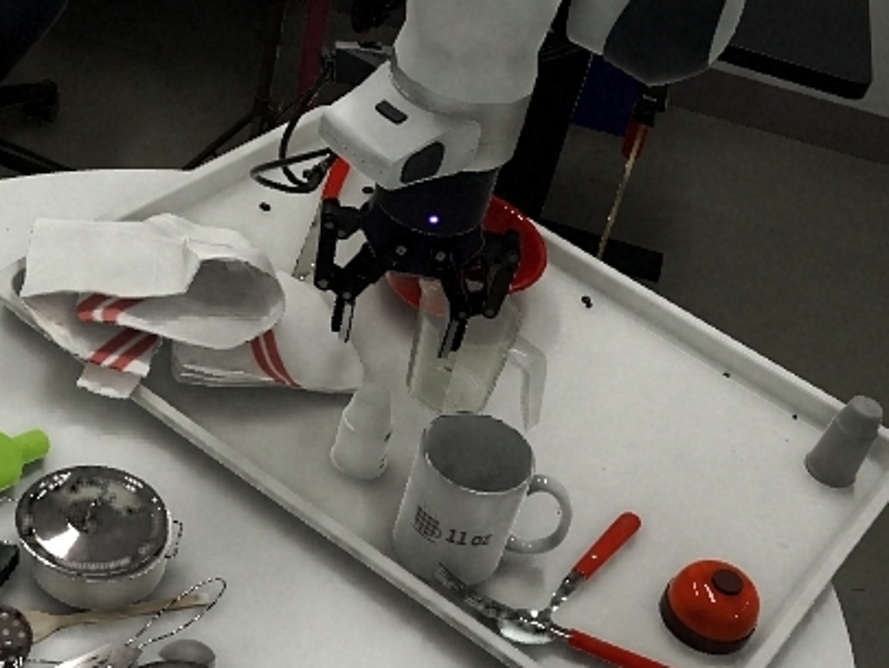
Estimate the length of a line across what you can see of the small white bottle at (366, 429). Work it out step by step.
True span: about 7.7 cm
Edges: (351, 478), (381, 384)
Span in the image = sqrt((381 - 351)^2 + (478 - 384)^2) = 99 px
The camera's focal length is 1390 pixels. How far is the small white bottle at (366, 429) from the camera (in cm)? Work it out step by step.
Distance from the camera = focal length * true span / span in the image = 1390 * 7.7 / 99 = 108.1 cm
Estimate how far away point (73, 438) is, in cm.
102.7
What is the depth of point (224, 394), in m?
1.085
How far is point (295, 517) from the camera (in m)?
1.016
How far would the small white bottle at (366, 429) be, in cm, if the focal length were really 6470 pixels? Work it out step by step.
Distance from the camera = focal length * true span / span in the image = 6470 * 7.7 / 99 = 503.2 cm
